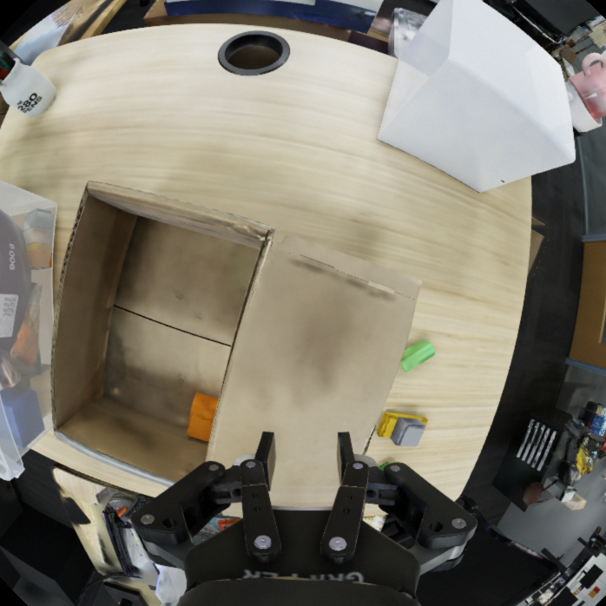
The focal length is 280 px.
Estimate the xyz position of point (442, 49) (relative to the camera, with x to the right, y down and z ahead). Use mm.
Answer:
(112, -210, 146)

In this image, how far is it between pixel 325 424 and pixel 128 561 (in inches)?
24.06

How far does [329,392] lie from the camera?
0.212 meters

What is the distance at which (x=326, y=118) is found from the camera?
11.24 inches

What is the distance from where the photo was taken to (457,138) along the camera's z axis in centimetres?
22.9

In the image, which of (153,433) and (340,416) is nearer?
(340,416)

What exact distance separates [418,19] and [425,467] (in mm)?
1281

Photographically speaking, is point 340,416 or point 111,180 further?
point 111,180

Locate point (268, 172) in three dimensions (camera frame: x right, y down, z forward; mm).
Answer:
(-38, -142, 285)

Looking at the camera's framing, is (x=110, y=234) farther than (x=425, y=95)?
Yes

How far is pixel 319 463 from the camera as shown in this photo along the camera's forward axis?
222mm

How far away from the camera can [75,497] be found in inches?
13.92

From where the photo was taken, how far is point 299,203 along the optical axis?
0.292 metres

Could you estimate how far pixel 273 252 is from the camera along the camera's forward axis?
19.0cm

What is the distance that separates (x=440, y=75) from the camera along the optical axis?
0.512 ft

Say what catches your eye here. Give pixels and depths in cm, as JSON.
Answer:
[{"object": "white cube", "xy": [510, 89], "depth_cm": 14.1}, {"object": "green toy bar", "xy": [424, 353], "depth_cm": 30.2}]

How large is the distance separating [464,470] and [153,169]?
2.031 feet

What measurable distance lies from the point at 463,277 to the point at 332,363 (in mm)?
230
